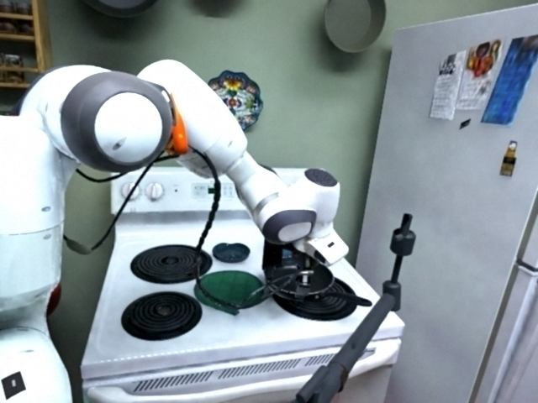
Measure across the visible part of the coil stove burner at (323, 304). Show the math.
True span: about 15.1 cm
Edge pixels: (289, 304), (344, 304)
Span in the image = 344 - 289 = 55 px
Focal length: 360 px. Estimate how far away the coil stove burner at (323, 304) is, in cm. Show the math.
Distance = focal length * true span / span in the image = 360 * 15.1 / 55 = 98.8 cm
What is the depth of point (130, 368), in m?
0.754
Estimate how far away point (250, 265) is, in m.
1.149
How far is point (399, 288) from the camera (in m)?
0.436
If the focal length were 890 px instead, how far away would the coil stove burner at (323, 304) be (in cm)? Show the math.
Distance = focal length * true span / span in the image = 890 * 15.1 / 55 = 244.3 cm
